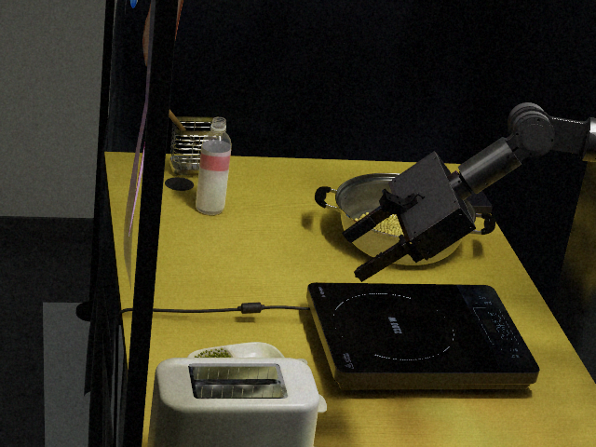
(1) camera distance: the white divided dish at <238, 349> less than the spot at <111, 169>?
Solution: yes
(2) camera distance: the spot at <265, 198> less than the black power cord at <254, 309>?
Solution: no
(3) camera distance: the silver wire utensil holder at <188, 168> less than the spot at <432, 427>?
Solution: no
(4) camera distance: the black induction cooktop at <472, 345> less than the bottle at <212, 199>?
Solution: yes
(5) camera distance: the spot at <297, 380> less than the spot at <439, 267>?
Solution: yes
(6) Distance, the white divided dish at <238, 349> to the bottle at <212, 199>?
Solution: 0.50m
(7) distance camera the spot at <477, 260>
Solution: 2.72m
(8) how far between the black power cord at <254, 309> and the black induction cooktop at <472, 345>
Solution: 0.38m
